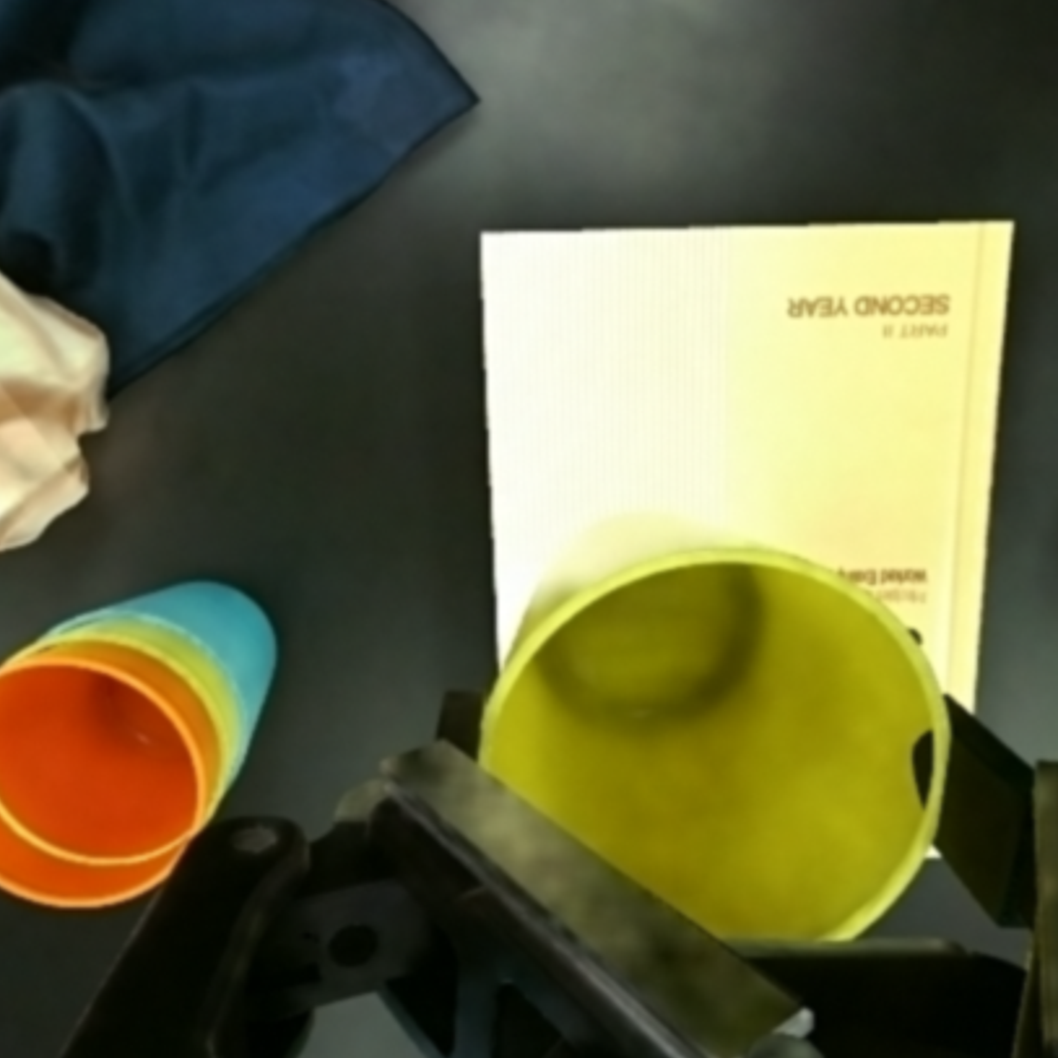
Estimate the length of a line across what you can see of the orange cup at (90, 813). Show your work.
Real span ≈ 7.8 cm
Opposite edges: (33, 655), (122, 899)
Span in pixels = √((122 − 33)² + (899 − 655)²) = 260 px
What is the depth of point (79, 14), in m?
0.318
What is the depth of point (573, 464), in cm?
33.2
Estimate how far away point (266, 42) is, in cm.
32.3
